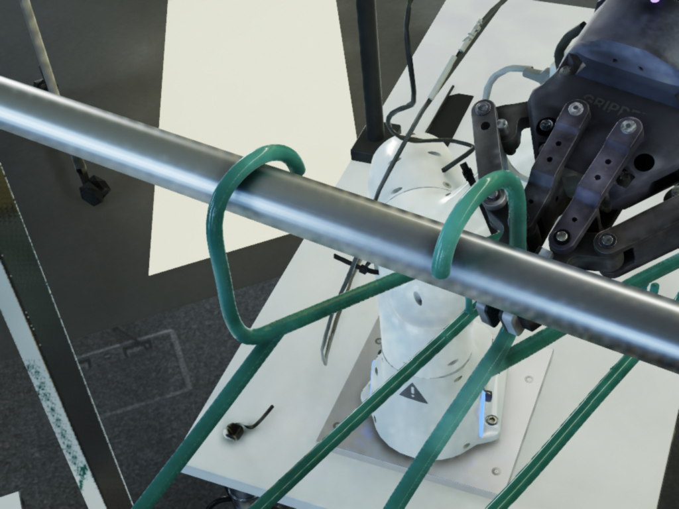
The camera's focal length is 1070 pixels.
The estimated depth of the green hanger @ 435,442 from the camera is 18.6 inches.
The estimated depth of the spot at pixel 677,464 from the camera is 87.0 inches.
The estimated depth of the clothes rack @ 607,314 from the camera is 15.5 inches.
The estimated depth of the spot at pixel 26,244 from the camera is 25.5 inches.
